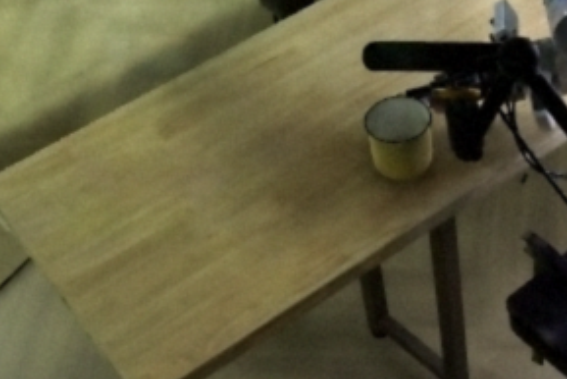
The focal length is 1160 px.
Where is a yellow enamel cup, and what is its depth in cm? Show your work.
Location: (403, 132)
Edge pixels: (398, 92), (398, 178)
Size in the image = 178 - 92 = 86 px
Physical size: about 12.4 cm
Distance = focal length * physical size / size in the image = 1160 * 12.4 / 86 = 167.3 cm
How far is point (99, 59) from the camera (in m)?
3.010
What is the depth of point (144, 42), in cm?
304.5
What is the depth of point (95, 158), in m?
1.767
